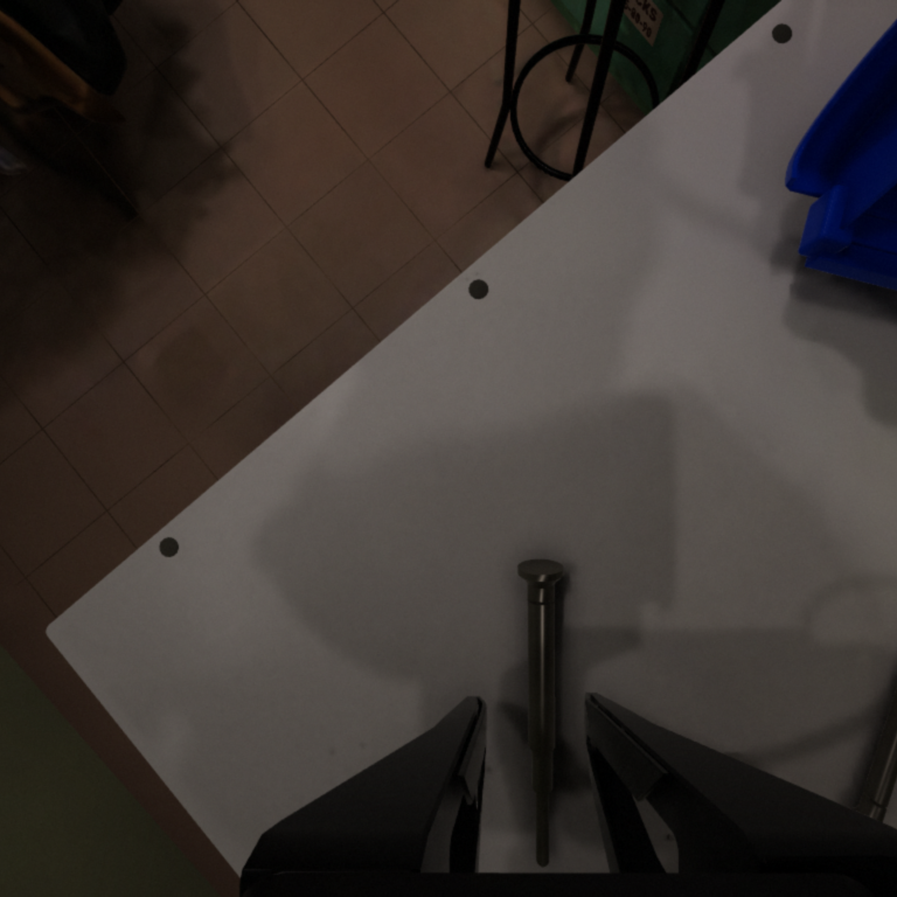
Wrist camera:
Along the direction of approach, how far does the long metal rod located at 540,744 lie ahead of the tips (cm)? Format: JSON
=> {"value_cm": 1.0}
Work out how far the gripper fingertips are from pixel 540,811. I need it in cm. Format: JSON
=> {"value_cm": 4.1}
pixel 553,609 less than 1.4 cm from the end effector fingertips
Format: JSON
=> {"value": false}
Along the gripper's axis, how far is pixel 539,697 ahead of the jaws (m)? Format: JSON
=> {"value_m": 0.009}
